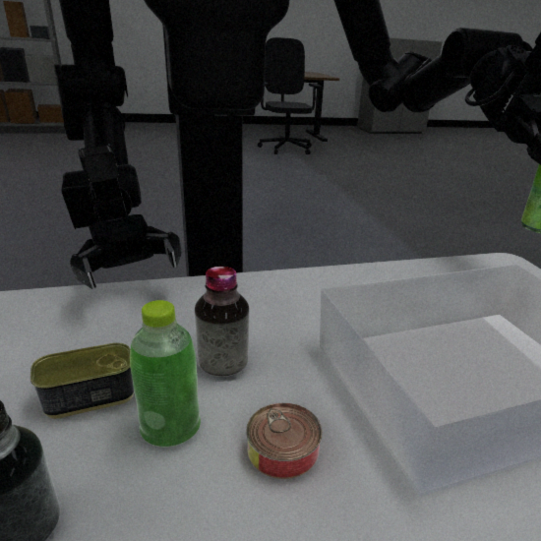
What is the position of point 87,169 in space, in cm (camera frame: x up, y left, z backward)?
(14.1, 25.8, -69.3)

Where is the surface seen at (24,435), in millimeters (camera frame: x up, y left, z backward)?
(-129, 190, -369)

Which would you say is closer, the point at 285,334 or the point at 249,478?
the point at 249,478

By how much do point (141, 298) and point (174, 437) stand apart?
0.324m

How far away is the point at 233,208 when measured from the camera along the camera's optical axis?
1.237 meters

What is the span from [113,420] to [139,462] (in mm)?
71

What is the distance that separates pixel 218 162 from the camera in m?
1.177

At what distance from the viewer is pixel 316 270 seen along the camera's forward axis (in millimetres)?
869

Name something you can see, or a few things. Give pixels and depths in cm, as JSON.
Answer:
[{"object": "white bin", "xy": [438, 381], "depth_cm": 58.4}, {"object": "dark bottle", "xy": [7, 487], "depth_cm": 34.3}, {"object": "green bottle", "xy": [177, 387], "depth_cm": 45.2}, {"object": "rectangular tin can", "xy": [84, 391], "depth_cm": 51.4}]

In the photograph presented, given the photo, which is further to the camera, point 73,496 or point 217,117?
point 217,117

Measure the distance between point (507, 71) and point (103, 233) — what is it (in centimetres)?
67.1

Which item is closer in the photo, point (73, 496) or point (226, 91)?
point (73, 496)

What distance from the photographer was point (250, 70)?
0.916 metres

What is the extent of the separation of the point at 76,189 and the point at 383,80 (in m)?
0.675

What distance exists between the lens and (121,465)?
465 mm

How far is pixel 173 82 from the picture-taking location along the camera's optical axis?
918mm

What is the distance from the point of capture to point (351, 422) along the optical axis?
1.712ft

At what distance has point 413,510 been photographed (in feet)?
1.378
